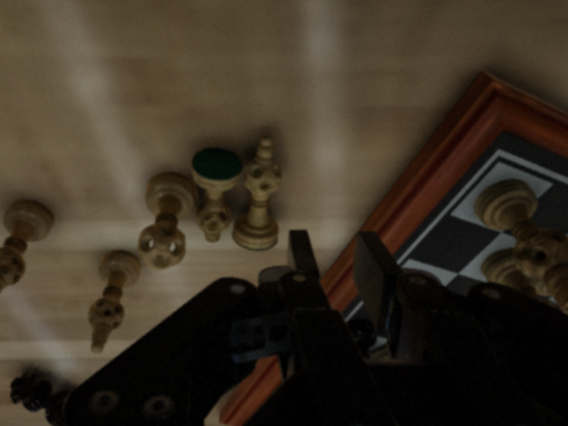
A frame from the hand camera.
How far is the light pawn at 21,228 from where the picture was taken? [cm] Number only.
23.9
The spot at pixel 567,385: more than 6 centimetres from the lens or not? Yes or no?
Yes
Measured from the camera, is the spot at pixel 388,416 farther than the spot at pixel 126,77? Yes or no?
No
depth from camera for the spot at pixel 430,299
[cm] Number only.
11.7
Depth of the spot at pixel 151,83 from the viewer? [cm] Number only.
21.0
